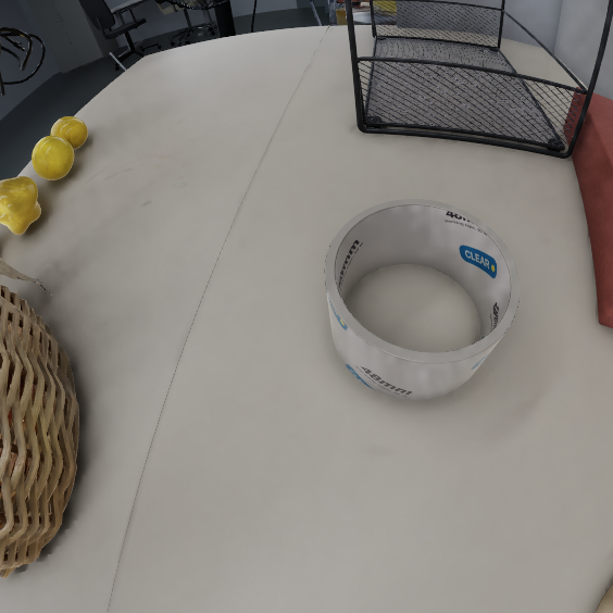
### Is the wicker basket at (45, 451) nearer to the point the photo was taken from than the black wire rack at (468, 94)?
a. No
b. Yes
b.

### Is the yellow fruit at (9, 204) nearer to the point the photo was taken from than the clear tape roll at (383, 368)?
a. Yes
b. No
b.

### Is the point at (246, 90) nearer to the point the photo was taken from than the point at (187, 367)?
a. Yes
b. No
b.

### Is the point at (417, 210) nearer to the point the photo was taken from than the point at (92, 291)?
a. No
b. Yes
b.

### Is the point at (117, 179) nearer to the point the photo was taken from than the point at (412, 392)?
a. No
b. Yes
a.

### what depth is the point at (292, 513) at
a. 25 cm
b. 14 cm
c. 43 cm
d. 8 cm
b.

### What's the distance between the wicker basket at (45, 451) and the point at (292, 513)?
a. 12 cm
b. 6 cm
a.

